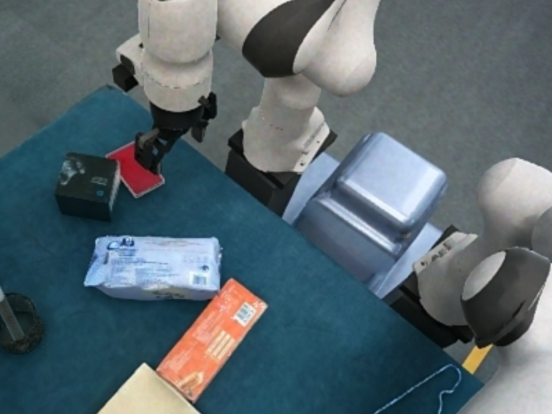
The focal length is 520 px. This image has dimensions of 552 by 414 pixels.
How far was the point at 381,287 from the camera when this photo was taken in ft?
5.30

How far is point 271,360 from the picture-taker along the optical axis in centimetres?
100.1

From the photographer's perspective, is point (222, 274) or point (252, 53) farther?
point (222, 274)

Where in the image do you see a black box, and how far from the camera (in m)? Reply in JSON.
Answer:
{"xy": [92, 187], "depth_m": 1.000}

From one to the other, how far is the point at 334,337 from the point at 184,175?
18.68 inches

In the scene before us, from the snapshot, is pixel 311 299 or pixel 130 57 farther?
pixel 311 299

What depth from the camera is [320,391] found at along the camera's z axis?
39.10 inches

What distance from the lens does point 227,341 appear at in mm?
948

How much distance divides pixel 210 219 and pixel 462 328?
1.853 feet

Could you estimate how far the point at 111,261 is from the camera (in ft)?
3.04

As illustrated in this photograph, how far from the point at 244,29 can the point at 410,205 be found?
729mm

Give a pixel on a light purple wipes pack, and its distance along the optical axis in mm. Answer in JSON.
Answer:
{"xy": [162, 279], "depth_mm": 927}

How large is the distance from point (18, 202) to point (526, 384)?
0.96 metres

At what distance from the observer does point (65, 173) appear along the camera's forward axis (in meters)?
1.00

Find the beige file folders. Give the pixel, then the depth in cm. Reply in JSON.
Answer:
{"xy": [147, 400], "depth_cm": 90.5}

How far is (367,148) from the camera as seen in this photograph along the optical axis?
126.3cm

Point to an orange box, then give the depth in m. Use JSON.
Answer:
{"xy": [187, 375], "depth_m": 0.901}

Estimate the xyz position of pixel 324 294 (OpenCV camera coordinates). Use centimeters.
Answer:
(9.9, 18.1, 109.1)

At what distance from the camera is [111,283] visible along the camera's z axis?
907 millimetres

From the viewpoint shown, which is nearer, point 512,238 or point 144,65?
point 144,65

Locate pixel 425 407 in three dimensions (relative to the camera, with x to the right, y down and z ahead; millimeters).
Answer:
(286, 386, 1022)
